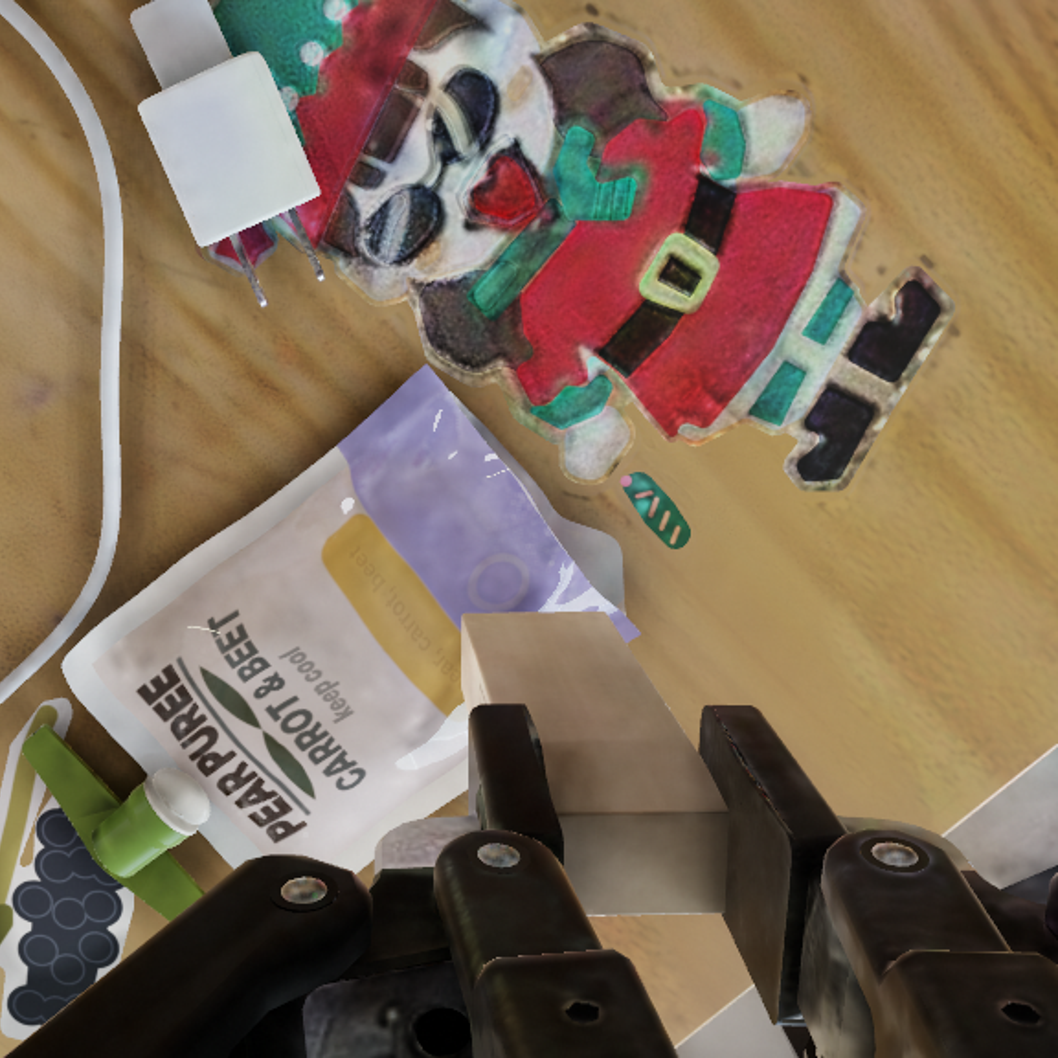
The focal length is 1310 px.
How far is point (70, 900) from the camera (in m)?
0.320
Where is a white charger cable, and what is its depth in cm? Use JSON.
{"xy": [19, 17], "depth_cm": 25.4}
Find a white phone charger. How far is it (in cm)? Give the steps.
Position in the image: (232, 184)
Opposite edges: (165, 172), (290, 118)
Span in the image = sqrt((290 - 165)^2 + (172 - 118)^2) = 136 px
Actual span: about 2.6 cm
Depth = focal length * actual span / span in the image = 1310 * 2.6 / 136 = 25.0 cm
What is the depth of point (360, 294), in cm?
28.1
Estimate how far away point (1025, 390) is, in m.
0.286
